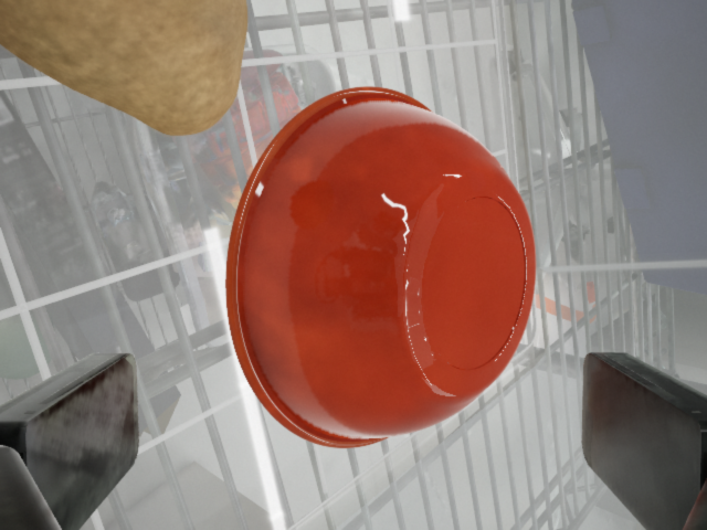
depth reading for the red bowl at column 432, row 296: 19.6 cm
closer to viewer the spot at pixel column 400, row 301 vs the spot at pixel column 4, row 407: The spot at pixel column 4, row 407
point-to-point distance the spot at pixel column 496, row 346–the red bowl at column 432, row 296: 4.9 cm
camera-to-spot at pixel column 496, row 346 distance: 22.7 cm
the spot at pixel column 423, row 134 range from camera: 20.7 cm
relative depth the spot at pixel column 534, row 271 wrt the spot at pixel column 661, row 505: 16.3 cm
camera range to the spot at pixel column 376, row 221: 18.6 cm
